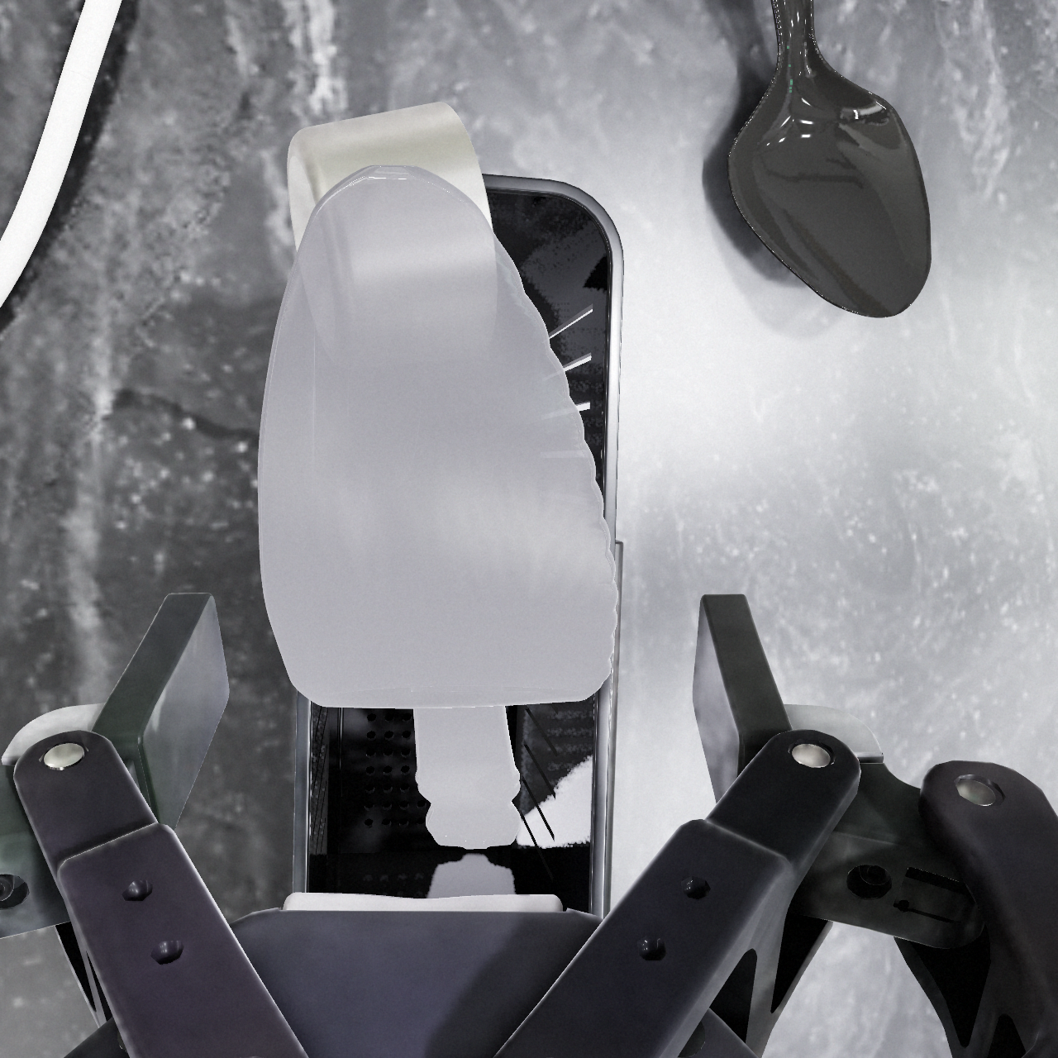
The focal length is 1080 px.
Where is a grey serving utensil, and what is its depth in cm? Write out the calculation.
Pixel: (423, 585)
Edges: (258, 536), (595, 477)
Apparent size = √((595 − 258)² + (536 − 477)²) = 342 px
Actual size ≈ 5.0 cm
Distance = focal length × actual size ÷ apparent size = 1080 × 5.0 ÷ 342 = 15.8 cm
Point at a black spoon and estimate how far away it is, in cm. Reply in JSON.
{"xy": [857, 209], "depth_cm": 32.1}
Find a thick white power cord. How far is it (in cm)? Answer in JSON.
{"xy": [26, 218], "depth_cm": 28.2}
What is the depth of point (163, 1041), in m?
0.094
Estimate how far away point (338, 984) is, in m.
0.106
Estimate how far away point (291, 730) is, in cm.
31.2
